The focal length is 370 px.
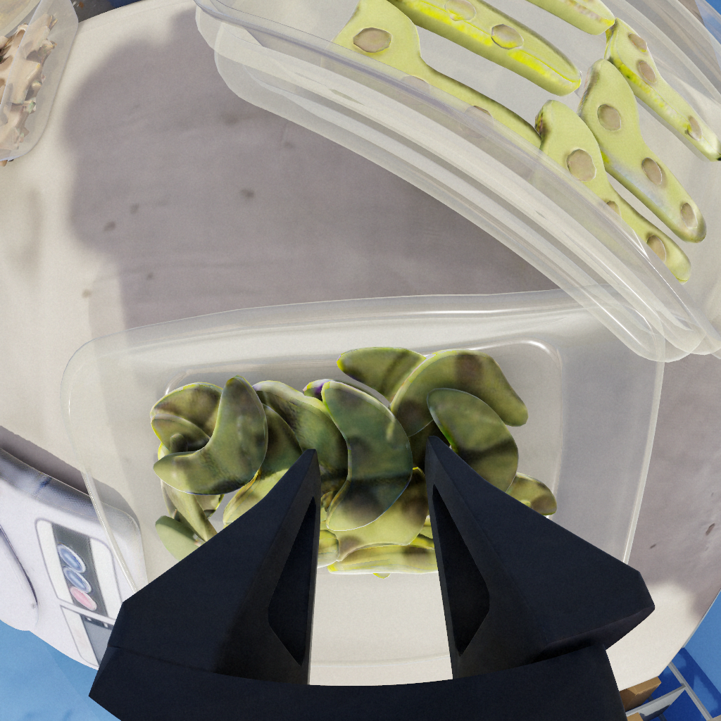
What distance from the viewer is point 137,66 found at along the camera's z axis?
111mm

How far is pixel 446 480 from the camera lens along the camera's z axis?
8.2cm

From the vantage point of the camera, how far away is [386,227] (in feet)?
0.405

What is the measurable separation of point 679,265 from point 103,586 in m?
0.278

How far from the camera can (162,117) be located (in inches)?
4.58

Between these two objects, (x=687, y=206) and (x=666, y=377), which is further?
(x=666, y=377)

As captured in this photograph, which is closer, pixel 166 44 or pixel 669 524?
pixel 166 44

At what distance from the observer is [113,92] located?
0.113 metres

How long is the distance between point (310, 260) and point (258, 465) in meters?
0.071

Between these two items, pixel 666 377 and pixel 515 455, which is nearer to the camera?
pixel 515 455

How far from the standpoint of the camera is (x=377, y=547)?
11.7 centimetres

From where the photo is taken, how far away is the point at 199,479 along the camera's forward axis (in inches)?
4.39

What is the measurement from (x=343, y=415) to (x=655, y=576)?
0.728 feet

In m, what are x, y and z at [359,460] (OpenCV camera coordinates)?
(0.000, 0.030, 0.108)

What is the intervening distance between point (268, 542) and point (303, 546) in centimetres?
3.8

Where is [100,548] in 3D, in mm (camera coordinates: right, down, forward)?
(-123, 89, 129)

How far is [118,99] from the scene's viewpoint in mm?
114
